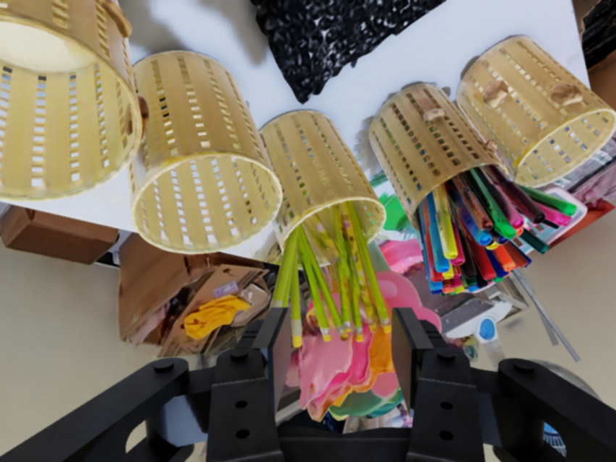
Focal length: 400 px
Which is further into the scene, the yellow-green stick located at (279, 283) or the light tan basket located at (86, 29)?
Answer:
The yellow-green stick
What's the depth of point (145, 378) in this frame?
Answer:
Approx. 4.0 inches
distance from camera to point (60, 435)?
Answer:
Approx. 3.2 inches
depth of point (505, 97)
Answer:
Approx. 12.1 inches
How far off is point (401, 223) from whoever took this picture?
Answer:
Approx. 18.6 inches
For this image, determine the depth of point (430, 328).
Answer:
Approx. 5.4 inches
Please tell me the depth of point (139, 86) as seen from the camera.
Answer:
Approx. 9.4 inches
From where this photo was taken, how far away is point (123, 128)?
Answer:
Approx. 7.6 inches
